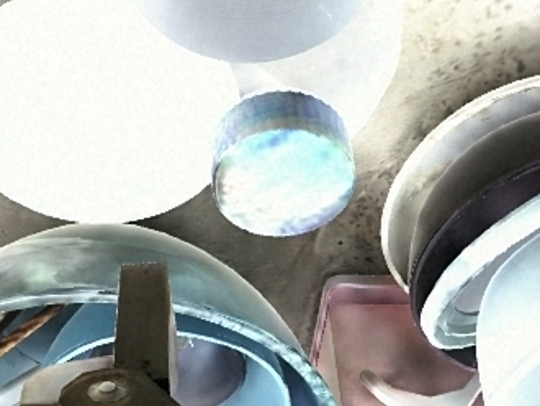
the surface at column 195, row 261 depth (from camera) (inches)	20.2
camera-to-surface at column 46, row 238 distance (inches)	20.3
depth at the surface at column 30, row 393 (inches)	4.9
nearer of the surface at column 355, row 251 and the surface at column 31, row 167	surface at column 31, row 167
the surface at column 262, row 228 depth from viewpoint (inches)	9.5
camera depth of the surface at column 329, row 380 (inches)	24.1
